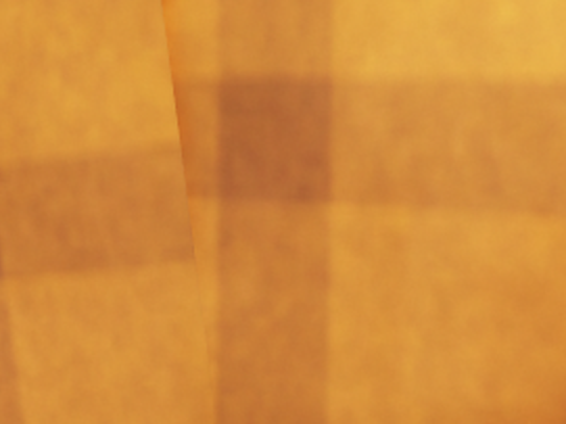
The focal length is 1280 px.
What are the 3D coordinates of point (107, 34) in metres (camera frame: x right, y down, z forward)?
(-0.020, -0.020, 0.146)

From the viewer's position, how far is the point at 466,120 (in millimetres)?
133

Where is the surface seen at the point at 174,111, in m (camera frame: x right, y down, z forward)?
(-0.012, -0.011, 0.146)

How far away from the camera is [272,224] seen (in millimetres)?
143

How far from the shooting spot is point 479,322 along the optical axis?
5.24 inches

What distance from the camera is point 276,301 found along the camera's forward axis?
14.4cm

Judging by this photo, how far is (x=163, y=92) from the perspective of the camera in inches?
5.73

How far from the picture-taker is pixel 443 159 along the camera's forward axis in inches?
5.29

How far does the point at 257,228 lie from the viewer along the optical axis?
0.472ft

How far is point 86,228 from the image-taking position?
0.150 metres

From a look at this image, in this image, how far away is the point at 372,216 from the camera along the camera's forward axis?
0.138m

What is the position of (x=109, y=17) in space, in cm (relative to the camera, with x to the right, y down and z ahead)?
(-2.0, -2.2, 14.6)
